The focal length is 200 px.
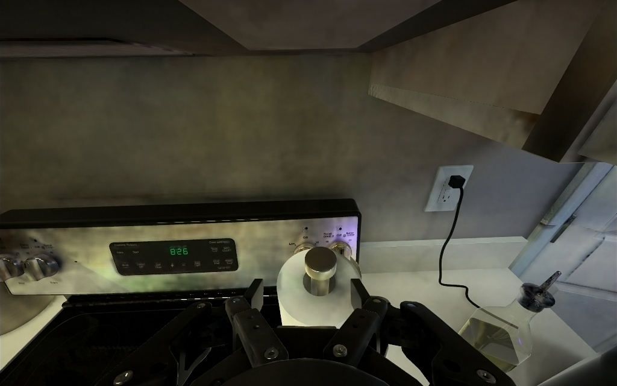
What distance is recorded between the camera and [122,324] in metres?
0.482

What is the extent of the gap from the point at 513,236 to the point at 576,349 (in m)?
0.256

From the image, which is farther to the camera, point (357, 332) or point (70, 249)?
point (70, 249)

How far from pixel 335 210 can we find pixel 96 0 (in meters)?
0.364

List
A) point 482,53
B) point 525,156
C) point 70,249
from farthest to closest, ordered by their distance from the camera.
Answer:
1. point 525,156
2. point 70,249
3. point 482,53

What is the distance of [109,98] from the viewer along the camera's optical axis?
1.155 feet

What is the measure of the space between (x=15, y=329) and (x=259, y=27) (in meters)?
0.867

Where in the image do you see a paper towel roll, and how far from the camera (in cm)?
[318, 262], 21.5 cm

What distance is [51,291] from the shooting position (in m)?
0.414

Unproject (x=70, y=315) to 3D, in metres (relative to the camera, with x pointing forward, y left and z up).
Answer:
(0.502, 0.599, -0.308)

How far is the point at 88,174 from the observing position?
1.400 feet

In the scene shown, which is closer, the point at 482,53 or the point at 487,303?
the point at 482,53

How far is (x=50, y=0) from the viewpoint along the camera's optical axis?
0.090 metres

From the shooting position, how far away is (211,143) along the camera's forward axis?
401 millimetres

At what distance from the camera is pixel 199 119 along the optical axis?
14.81 inches

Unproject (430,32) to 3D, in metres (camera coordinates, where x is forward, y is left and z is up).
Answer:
(0.185, -0.114, 0.149)

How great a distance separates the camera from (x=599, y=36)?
0.080 m

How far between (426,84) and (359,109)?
0.625ft
